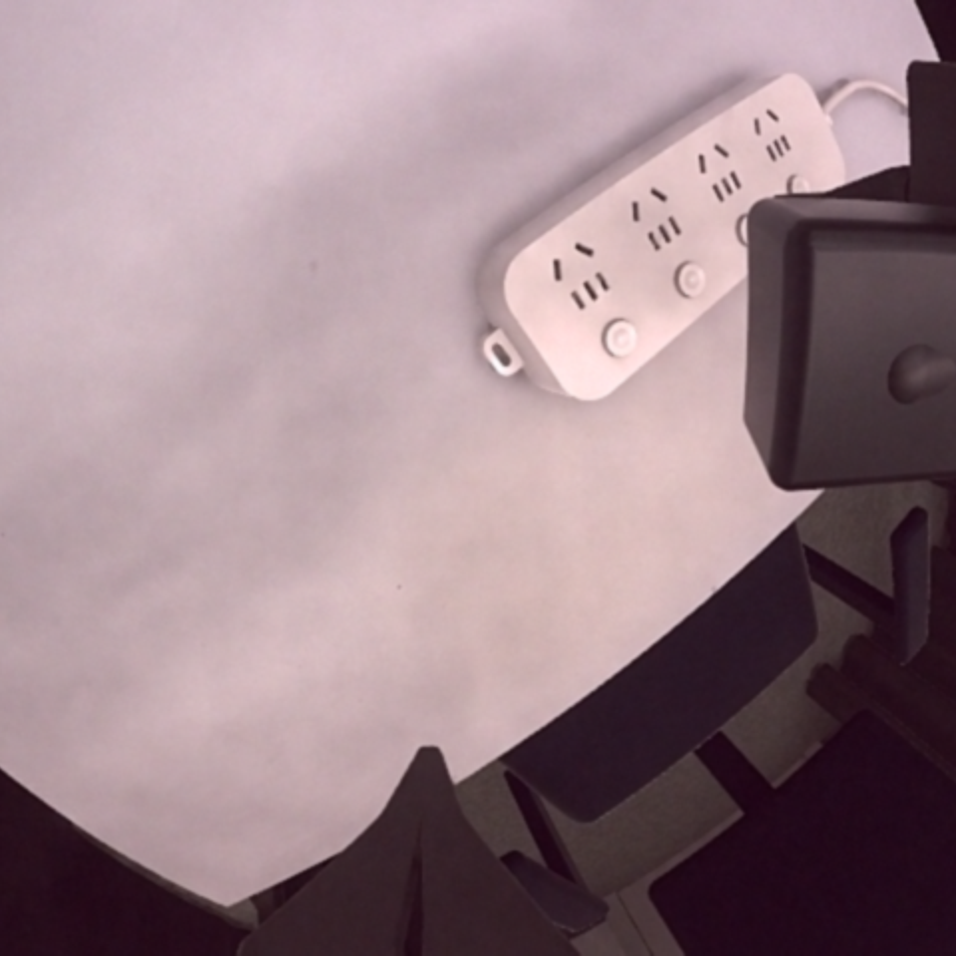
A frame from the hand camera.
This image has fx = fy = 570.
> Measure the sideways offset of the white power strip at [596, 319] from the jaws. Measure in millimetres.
60 to the right
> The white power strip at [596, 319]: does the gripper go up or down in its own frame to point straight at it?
up
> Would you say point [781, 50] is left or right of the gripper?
right
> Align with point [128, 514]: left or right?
left
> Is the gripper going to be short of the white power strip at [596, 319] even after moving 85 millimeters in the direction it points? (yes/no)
yes
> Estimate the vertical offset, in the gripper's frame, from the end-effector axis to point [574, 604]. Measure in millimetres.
49 down
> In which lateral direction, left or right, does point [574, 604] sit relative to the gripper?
right
